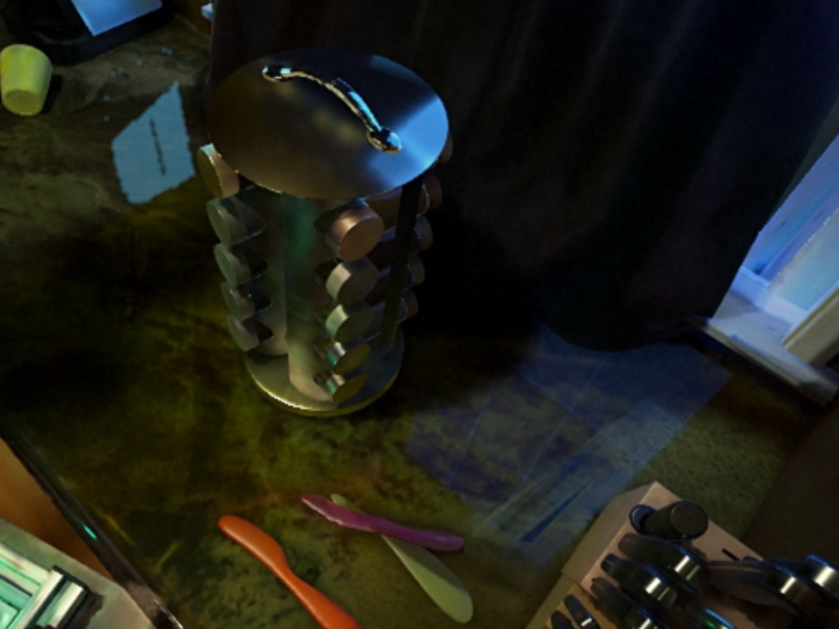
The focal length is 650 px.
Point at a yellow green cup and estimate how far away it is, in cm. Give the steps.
Pixel: (21, 87)
Edge pixels: (25, 46), (25, 115)
Span in the image = 115 - 46 = 69 px
Actual span ≈ 10.3 cm
Depth = focal length · actual span / span in the image = 650 · 10.3 / 69 = 97.0 cm
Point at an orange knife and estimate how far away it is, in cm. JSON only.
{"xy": [227, 524], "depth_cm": 63.6}
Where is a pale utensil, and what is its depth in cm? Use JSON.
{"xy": [447, 599], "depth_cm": 60.5}
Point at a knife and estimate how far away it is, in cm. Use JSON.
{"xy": [785, 590], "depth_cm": 32.1}
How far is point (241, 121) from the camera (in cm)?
48.6
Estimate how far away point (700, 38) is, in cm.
53.2
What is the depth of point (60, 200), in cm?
89.6
